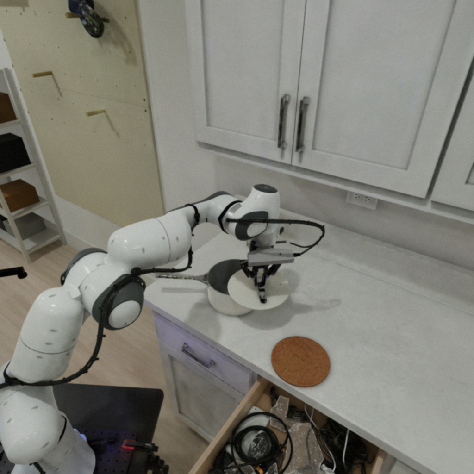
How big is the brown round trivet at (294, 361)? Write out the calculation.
Physical span ≈ 18.4 cm
Opposite edges: (271, 361), (330, 361)
Apparent span = 330 - 271 = 59 px
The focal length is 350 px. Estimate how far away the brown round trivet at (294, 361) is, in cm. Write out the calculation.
Depth = focal length · physical span / apparent span = 350 · 18.4 / 59 = 109.2 cm
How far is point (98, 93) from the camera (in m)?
1.954
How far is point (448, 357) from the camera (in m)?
1.111
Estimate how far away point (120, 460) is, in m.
1.030
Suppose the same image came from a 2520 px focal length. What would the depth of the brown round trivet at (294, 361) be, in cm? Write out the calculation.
Depth = focal length · physical span / apparent span = 2520 · 18.4 / 59 = 785.9 cm
